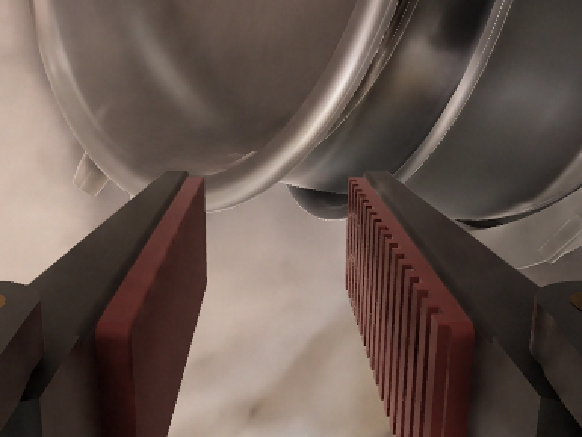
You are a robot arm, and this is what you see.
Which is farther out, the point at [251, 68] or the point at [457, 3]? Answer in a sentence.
Between the point at [251, 68] and the point at [457, 3], the one lying at greater depth is the point at [251, 68].
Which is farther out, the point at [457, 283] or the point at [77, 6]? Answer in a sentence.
Between the point at [457, 283] and the point at [77, 6], the one lying at greater depth is the point at [77, 6].
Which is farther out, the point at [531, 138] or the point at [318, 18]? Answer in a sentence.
Between the point at [531, 138] and the point at [318, 18], the one lying at greater depth is the point at [318, 18].
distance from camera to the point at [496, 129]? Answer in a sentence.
The camera is separated from the point at [496, 129] by 20.3 centimetres.
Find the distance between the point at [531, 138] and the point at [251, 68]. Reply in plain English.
Straight-line distance, the point at [531, 138] to the point at [251, 68]: 12.9 centimetres.
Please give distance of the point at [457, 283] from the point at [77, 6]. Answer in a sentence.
The distance of the point at [457, 283] from the point at [77, 6] is about 29.7 centimetres.
